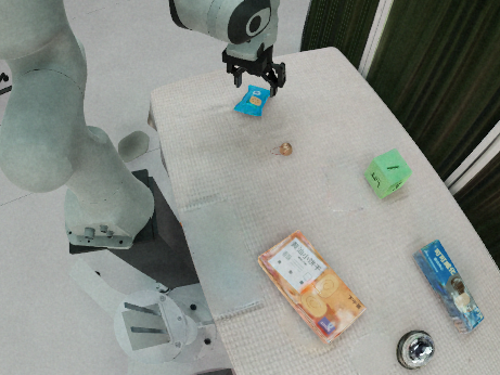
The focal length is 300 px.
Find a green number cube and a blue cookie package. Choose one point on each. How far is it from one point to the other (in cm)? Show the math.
Green number cube: at (395, 170), depth ≈ 62.7 cm
Blue cookie package: at (454, 308), depth ≈ 48.9 cm
Difference across the image ≈ 29.6 cm
Depth difference = 62.7 - 48.9 = 13.8 cm
Distance = √(difference across the image² + depth difference²) = √(29.6² + 13.8²) = 32.7 cm
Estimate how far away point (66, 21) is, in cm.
25.0
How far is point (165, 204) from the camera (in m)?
0.71
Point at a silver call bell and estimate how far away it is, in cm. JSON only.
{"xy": [415, 357], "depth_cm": 42.9}
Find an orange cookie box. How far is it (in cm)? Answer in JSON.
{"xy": [321, 314], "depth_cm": 47.3}
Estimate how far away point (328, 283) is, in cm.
50.9
